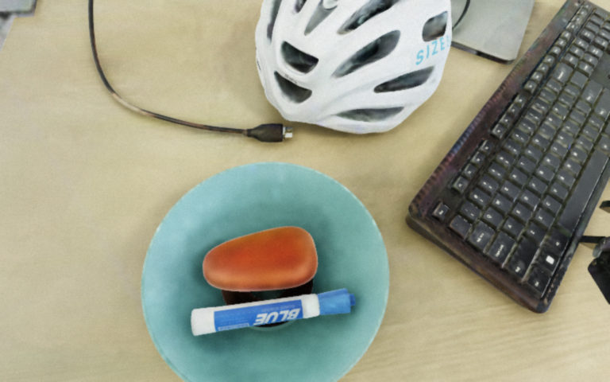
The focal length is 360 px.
Input: Tell me if the black cable at [269, 134] is nearer to the camera than 70 centimeters. Reply YES or NO.
Output: YES
Input: What's the camera's distance to the blue marker at [276, 312], in cm?
Output: 26.2 centimeters
Input: What is the depth value of the black keyboard at [546, 116], in cm?
Output: 38.7 centimeters
Input: How far is the blue marker at [276, 312] to the black keyboard at [546, 116], in cm?
Output: 35.0 centimeters
